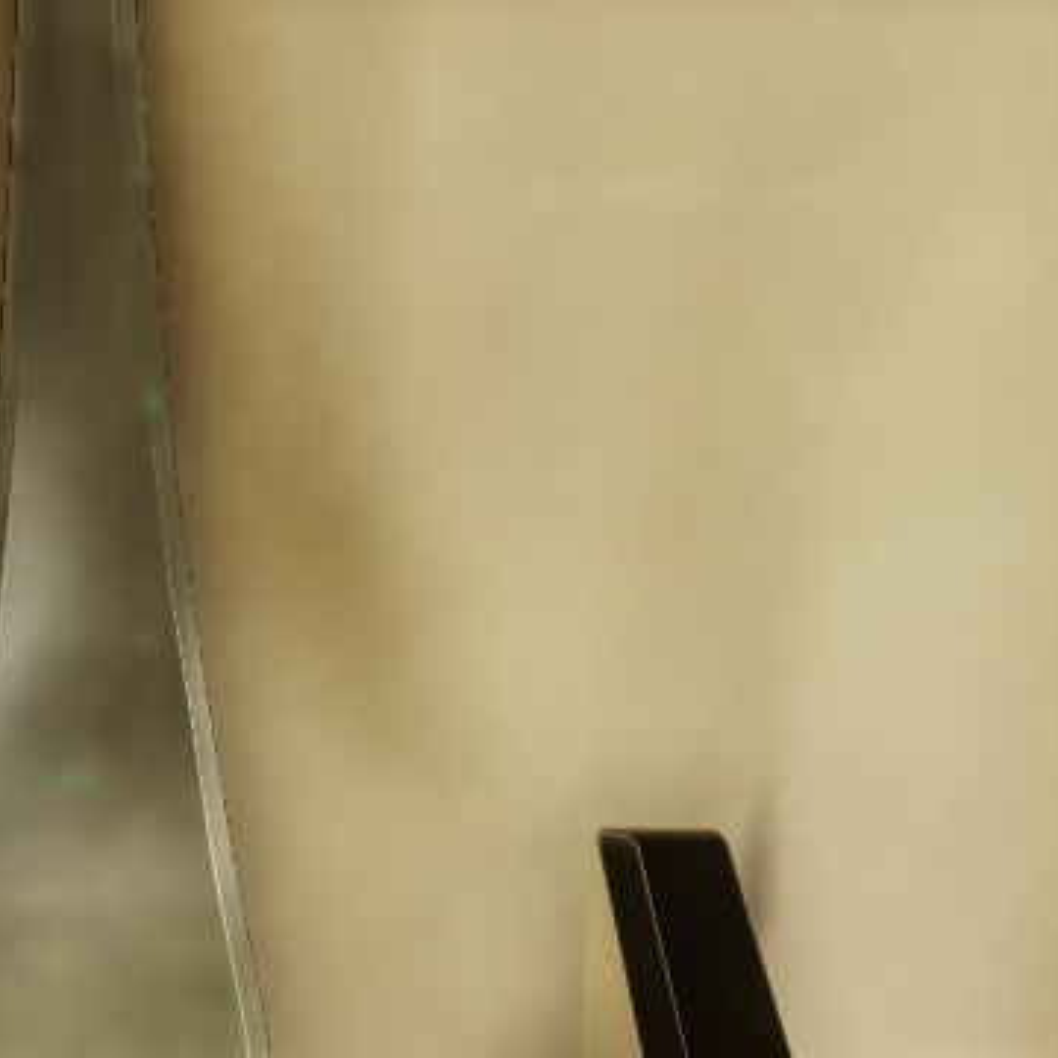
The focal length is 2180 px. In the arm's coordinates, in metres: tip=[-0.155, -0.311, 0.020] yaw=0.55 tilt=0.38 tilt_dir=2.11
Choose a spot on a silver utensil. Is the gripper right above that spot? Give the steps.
Silver utensil: at (36, 889)
Spot straight below the gripper: (181, 912)
Gap right in the image: about -0.008 m
Gap up in the image: about 0.001 m
Image right, in the arm's axes = (cos(yaw), sin(yaw)) = (cos(0.55), sin(0.55)) = (0.853, 0.523)
Image up, in the arm's axes = (-sin(yaw), cos(yaw)) = (-0.523, 0.853)
Move = gap right * image right + gap up * image up = -0.008 * (0.853, 0.523) + 0.001 * (-0.523, 0.853) = (-0.007, -0.003) m
New position = tip + move = (-0.155, -0.311) + (-0.007, -0.003) = (-0.162, -0.314) m
Length of the move = sqrt((-0.007)^2 + (-0.003)^2) = 0.008 m
Lined up (within 0.02 m)? 0.008 < 0.02, so yes
